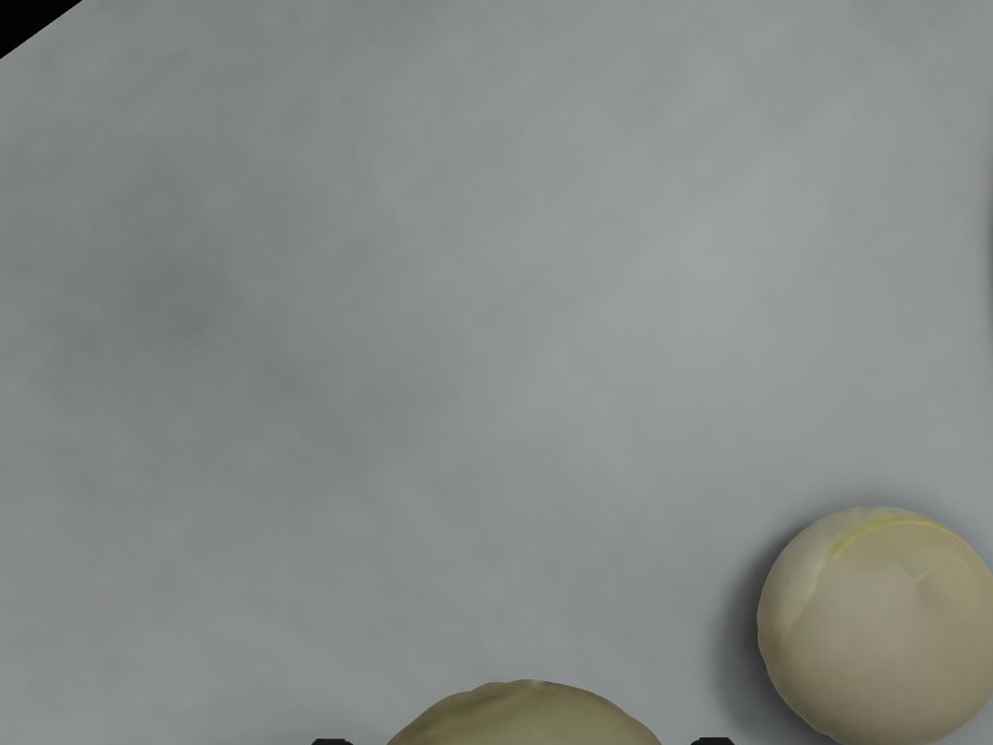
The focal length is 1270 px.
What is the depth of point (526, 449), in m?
0.284
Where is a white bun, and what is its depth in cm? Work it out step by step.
Pixel: (881, 599)
Edges: (797, 714), (968, 544)
Span in pixels = √((968 - 797)² + (714 - 544)²) = 241 px
Actual span ≈ 5.1 cm
Distance from the camera = focal length × actual span / span in pixels = 1270 × 5.1 / 241 = 26.9 cm
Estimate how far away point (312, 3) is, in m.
0.276
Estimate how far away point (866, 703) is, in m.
0.254
